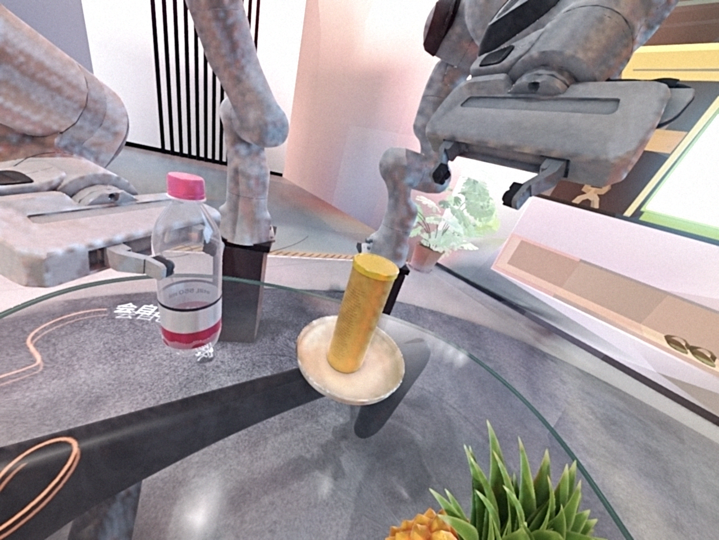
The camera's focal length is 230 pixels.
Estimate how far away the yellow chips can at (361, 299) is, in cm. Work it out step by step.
Physical size ≈ 20.9 cm
Opposite edges: (334, 369), (379, 256)
Size in the image = √((379 − 334)² + (369 − 256)²) = 122 px
Distance = focal length × physical size / size in the image = 230 × 20.9 / 122 = 39.4 cm
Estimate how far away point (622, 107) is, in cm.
18.3
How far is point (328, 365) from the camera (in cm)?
41.1
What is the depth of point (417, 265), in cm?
210.0
